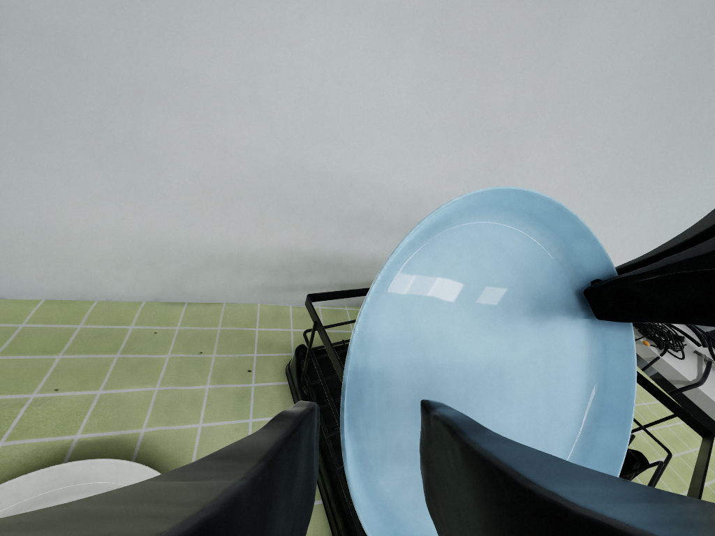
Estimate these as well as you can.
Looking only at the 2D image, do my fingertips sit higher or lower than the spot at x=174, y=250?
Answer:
lower
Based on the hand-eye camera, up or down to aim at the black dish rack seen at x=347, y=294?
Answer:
up
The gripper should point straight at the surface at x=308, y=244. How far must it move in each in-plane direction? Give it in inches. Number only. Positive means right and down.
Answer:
-2.7, -4.0
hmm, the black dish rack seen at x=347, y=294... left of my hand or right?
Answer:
left
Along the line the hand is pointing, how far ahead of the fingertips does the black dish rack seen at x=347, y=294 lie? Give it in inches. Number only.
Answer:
8.6
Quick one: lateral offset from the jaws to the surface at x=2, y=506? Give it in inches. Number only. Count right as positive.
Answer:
-9.7
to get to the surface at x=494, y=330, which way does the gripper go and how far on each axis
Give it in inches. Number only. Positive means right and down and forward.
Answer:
2.7, -0.8, 2.4
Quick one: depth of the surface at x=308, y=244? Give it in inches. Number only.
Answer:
14.2
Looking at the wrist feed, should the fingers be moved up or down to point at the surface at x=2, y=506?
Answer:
down
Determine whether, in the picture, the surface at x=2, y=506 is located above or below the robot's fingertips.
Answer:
below
